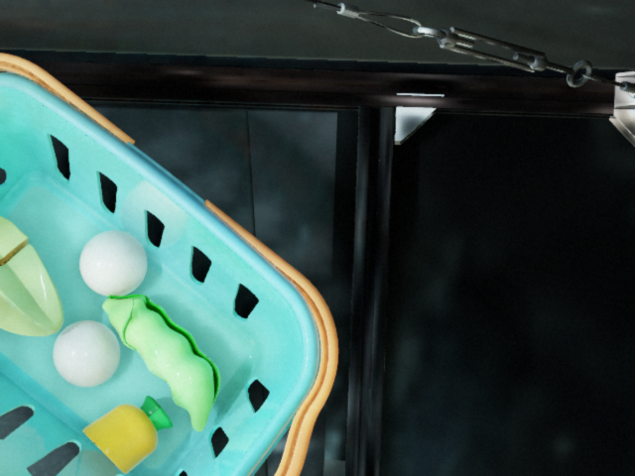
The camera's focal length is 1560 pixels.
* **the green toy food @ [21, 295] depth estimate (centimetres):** 86.5
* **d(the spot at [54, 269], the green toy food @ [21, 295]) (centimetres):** 4.3
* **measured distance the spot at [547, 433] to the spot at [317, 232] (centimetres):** 17.6
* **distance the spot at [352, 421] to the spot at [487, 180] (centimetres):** 16.0
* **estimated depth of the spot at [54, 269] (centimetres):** 90.4
